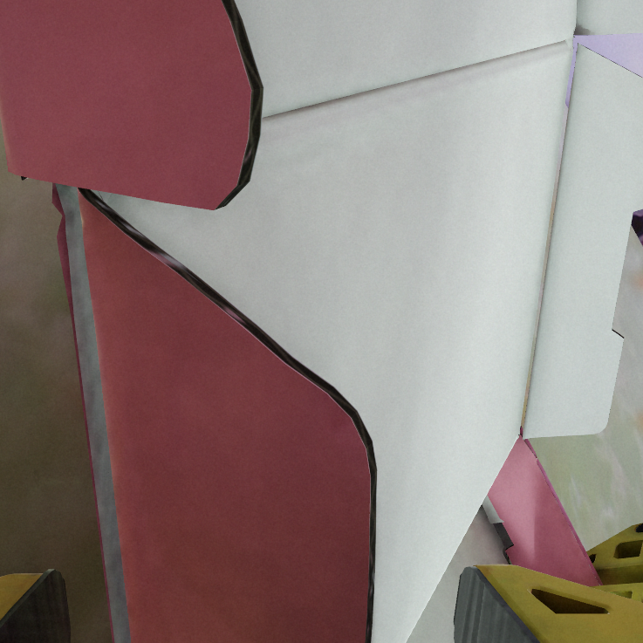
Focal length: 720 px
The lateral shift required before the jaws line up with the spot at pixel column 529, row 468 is 96 mm right.
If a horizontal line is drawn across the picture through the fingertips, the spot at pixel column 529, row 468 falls above it.
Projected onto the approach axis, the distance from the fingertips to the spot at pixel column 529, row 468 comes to 137 mm.
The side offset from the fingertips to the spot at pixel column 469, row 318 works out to 48 mm right.
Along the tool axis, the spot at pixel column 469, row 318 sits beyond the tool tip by 76 mm.
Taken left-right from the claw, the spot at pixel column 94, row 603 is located 35 mm left.
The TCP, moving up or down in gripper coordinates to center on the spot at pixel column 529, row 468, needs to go 88 mm down.
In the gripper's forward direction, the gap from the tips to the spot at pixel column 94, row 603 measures 43 mm.
